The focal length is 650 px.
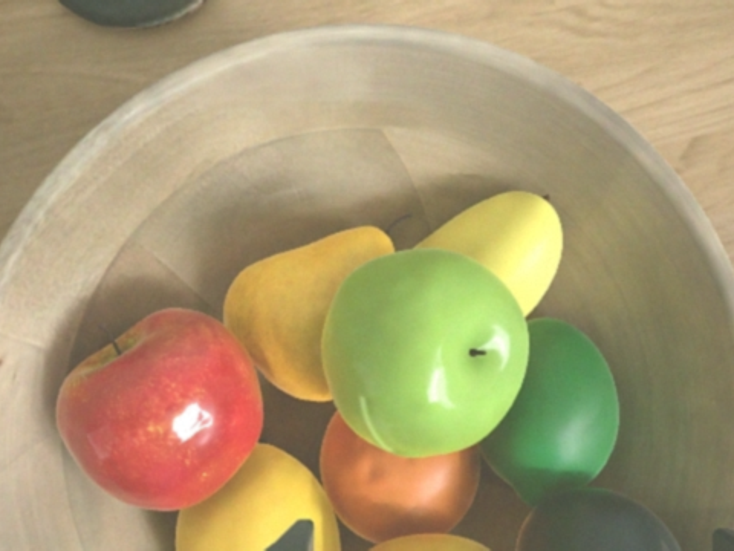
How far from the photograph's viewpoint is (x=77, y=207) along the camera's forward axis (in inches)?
10.42

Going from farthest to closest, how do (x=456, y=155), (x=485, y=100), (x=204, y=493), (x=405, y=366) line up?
(x=456, y=155) > (x=485, y=100) > (x=204, y=493) > (x=405, y=366)

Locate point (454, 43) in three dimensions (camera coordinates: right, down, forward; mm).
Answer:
(37, -99, 276)

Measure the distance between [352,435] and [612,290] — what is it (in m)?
0.141

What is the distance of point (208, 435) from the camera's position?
24.3cm

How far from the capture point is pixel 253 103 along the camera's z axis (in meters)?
0.287

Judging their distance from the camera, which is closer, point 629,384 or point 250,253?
point 629,384

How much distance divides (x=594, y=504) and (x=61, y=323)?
0.745 ft

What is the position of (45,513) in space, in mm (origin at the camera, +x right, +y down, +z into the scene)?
(-128, 94, 258)

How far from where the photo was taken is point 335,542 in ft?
0.904

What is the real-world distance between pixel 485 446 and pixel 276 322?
4.19 inches

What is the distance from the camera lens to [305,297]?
0.915 feet

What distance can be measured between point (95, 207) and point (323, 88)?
11.0 cm

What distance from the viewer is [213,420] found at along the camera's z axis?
243 mm

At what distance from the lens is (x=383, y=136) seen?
12.31 inches

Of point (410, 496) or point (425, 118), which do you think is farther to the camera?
point (425, 118)

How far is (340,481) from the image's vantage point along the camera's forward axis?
0.923 ft
